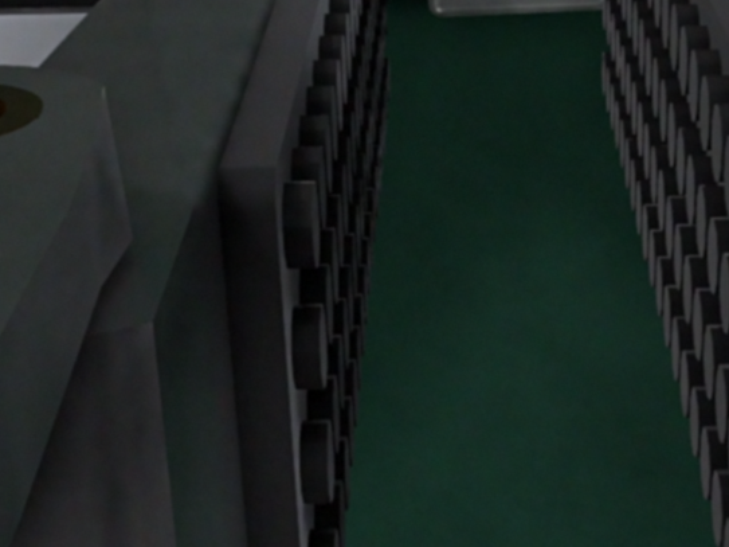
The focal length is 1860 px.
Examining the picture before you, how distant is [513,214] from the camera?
0.179m

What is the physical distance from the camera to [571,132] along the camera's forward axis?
0.584 feet

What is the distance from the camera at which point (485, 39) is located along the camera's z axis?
177 mm

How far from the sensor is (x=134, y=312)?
5.0 centimetres

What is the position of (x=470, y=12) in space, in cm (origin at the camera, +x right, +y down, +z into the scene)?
(0.8, -2.1, 14.9)

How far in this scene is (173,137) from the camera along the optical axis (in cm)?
6.4

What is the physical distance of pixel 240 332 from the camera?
0.214 feet

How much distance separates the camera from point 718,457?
77 millimetres

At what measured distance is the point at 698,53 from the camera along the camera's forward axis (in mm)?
80

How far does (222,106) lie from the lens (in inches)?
2.67

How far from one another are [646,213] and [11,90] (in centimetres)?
5.5

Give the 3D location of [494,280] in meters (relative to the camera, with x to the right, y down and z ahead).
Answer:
(0.013, 0.001, 0.180)

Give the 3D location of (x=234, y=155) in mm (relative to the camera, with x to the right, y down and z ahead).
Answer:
(-5, -4, 65)

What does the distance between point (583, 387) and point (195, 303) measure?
0.127 m

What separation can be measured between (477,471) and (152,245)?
5.13 inches
